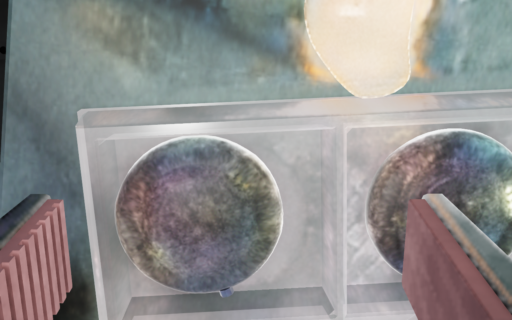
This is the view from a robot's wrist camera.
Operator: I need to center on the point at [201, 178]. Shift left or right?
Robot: left
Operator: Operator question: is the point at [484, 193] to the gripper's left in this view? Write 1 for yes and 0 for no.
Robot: 0
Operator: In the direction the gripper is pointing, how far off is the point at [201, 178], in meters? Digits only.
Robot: 0.029
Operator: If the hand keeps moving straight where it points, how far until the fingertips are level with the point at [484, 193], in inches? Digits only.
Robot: 1.2
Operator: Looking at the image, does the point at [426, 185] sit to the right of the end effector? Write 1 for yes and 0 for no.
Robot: 1
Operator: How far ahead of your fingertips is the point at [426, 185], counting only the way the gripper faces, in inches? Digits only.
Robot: 1.2
